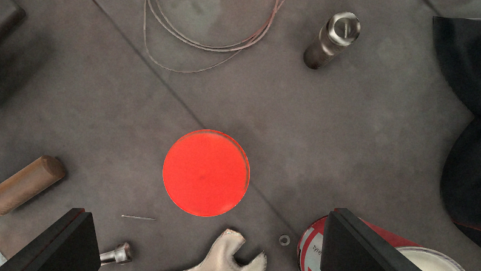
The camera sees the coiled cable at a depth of 192 mm.
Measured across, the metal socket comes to 21 mm.
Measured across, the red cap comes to 54 mm.
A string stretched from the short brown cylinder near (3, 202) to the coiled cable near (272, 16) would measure 255 mm.
